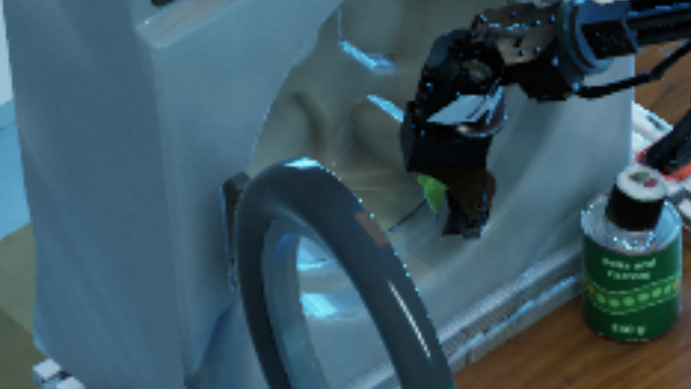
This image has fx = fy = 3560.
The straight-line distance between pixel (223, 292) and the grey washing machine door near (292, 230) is 0.14 m.
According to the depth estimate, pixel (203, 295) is 2.13 m from the camera.
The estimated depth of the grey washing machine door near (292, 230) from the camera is 2.01 m.
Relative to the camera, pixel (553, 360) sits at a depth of 2.34 m.
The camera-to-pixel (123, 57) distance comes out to 2.02 m.
